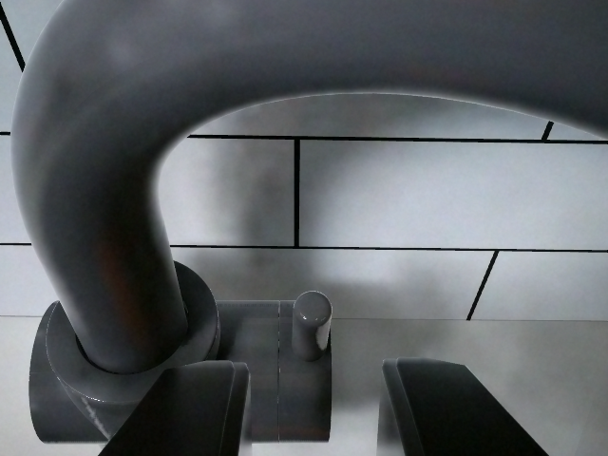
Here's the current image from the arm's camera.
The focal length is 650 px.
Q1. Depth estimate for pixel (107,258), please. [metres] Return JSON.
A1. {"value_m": 0.095}

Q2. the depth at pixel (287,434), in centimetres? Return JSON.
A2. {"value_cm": 13.6}

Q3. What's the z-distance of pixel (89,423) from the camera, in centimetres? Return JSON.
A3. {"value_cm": 13.2}

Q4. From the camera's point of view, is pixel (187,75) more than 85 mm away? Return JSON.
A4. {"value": false}

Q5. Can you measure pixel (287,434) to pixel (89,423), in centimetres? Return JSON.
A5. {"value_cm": 4.0}

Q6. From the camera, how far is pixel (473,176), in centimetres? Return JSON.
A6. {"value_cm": 13.8}

